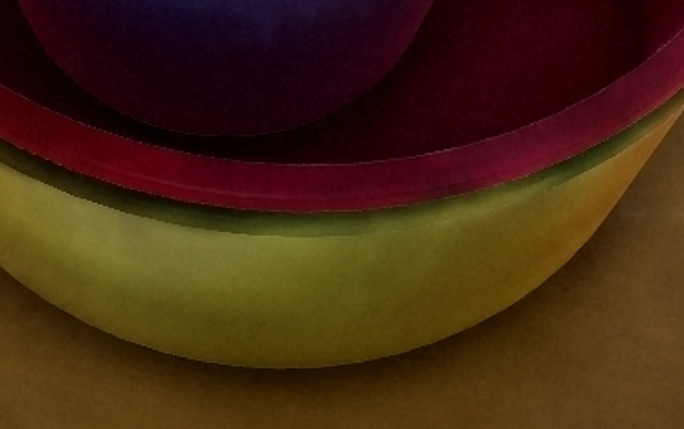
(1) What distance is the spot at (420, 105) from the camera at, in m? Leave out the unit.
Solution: 0.287
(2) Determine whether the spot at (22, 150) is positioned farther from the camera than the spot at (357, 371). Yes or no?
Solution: no
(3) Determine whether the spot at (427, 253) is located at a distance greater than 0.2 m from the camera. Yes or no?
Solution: yes
